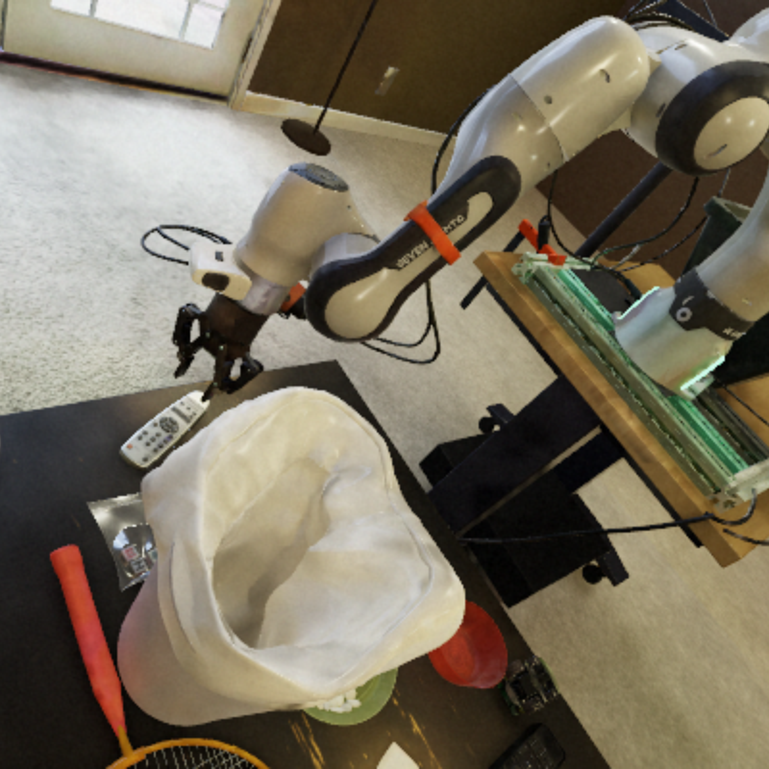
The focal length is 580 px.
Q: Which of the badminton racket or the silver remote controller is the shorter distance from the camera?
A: badminton racket
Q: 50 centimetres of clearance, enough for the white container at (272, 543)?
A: Yes
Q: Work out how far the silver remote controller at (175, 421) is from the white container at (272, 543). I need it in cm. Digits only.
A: 29.8
